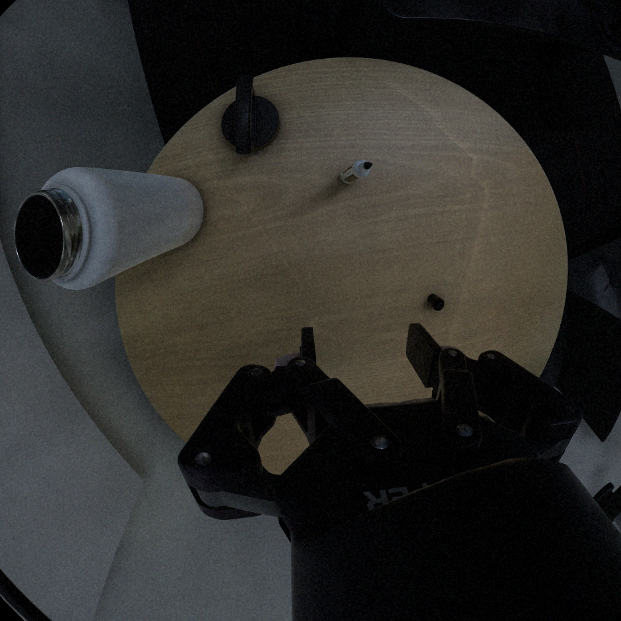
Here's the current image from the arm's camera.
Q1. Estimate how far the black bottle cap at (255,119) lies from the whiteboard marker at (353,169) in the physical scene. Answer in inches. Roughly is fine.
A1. 6

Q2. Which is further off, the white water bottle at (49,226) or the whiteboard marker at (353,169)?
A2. whiteboard marker

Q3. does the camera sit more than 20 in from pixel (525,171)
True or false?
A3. false

